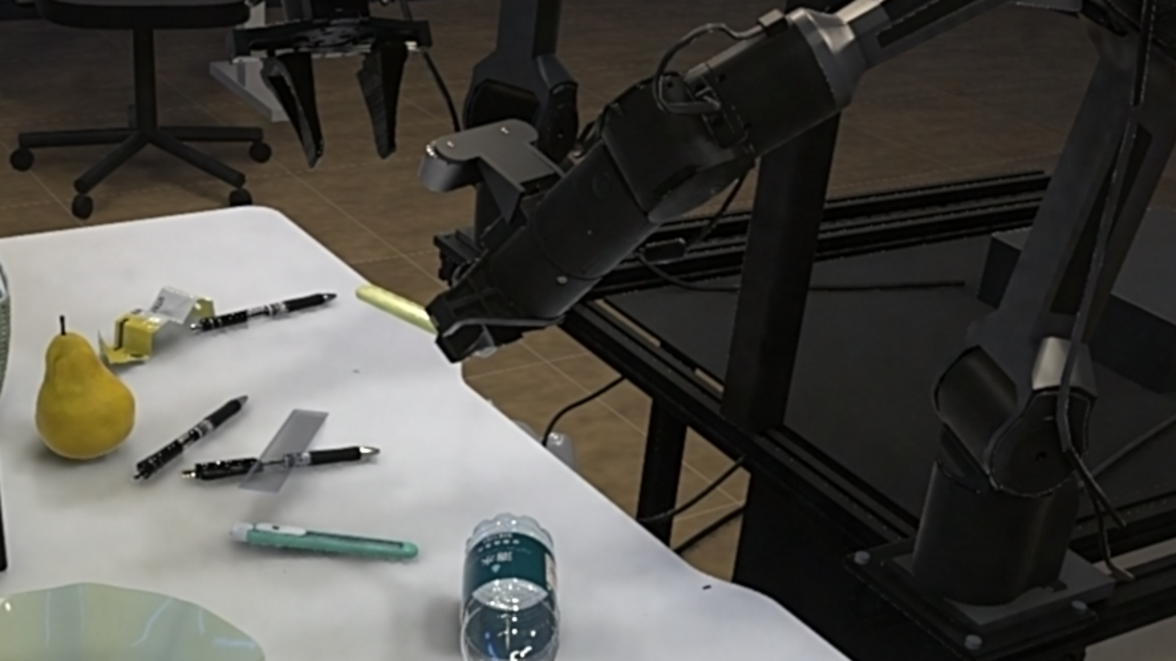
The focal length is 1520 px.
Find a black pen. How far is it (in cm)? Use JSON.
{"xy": [211, 420], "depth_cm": 114.8}
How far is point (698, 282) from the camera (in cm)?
151.2
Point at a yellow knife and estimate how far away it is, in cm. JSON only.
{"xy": [405, 309], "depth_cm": 100.4}
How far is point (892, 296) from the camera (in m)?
1.52
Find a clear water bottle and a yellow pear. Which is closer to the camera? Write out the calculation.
Clear water bottle: pixel (502, 578), depth ≈ 90.5 cm
Yellow pear: pixel (85, 405), depth ≈ 107.4 cm
Depths: 90.5 < 107.4
Closer: clear water bottle
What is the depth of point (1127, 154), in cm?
79.9
